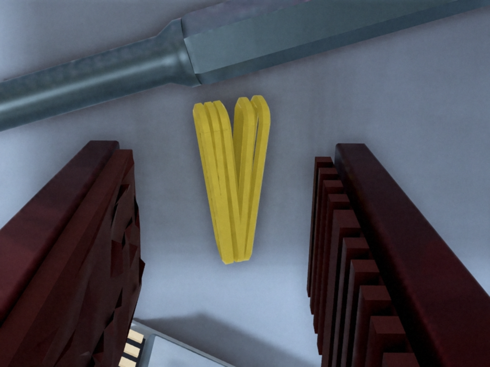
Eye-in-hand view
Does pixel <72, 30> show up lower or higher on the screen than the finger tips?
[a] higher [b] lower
a

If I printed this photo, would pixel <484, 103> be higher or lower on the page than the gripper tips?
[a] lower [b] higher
b

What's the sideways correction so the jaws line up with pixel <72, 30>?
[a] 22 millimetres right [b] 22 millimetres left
b

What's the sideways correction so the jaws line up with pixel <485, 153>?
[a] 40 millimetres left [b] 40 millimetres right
b

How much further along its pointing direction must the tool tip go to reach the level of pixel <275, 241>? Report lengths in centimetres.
1.2 centimetres

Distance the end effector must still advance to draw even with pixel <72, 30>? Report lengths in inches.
0.5 inches

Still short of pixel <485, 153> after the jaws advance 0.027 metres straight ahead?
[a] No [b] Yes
a

